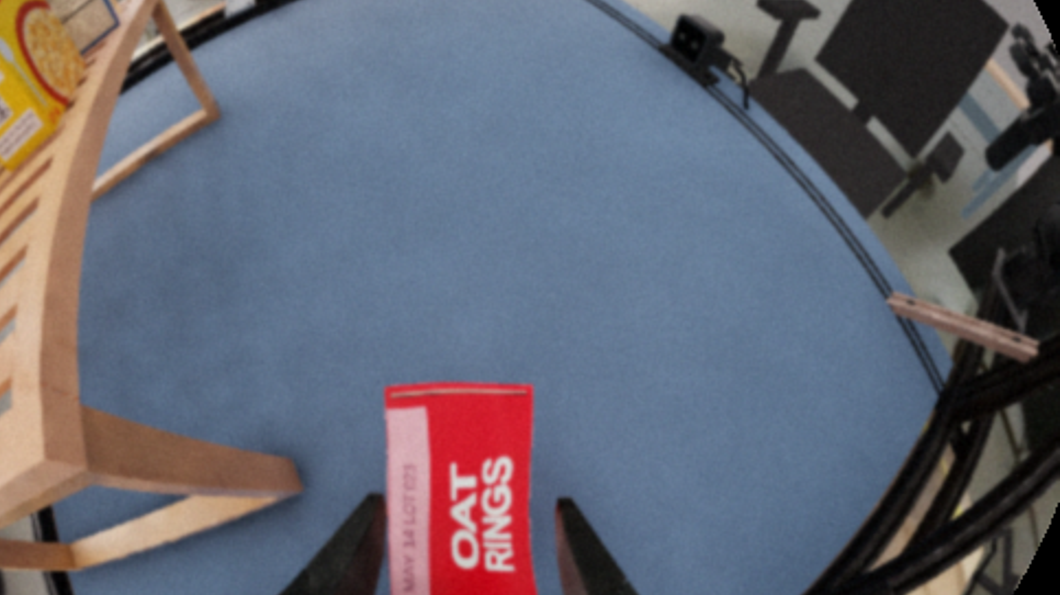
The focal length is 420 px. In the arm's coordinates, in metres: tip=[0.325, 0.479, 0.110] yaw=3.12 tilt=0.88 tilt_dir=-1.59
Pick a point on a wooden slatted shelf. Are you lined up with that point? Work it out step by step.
Wooden slatted shelf: pixel (220, 479)
Spot straight below the gripper: (483, 495)
Offset right in the picture ≈ -0.105 m
Offset up in the picture ≈ -0.003 m
Picture right, in the arm's axes = (cos(yaw), sin(yaw)) = (cos(3.12), sin(3.12)) = (-1.000, 0.022)
Picture up, in the arm's axes = (-sin(yaw), cos(yaw)) = (-0.022, -1.000)
Move = offset right × picture right + offset up × picture up = -0.105 × (-1.000, 0.022) + (-0.003) × (-0.022, -1.000) = (0.105, 0.001) m
Goal = tip + move = (0.325, 0.479) + (0.105, 0.001) = (0.430, 0.480) m
Distance to move = √(0.105² + 0.001²) = 0.105 m
Lined up (within 0.02 m)? 0.105 ≥ 0.02, so no
